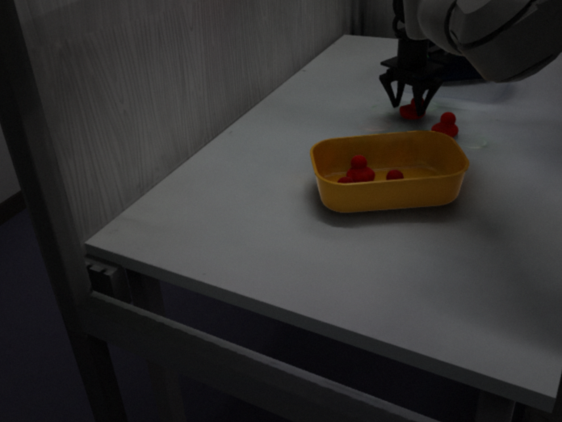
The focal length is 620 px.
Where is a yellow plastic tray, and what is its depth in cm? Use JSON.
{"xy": [438, 166], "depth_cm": 108.3}
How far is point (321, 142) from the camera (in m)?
1.086
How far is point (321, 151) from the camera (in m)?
1.092
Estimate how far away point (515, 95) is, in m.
1.311
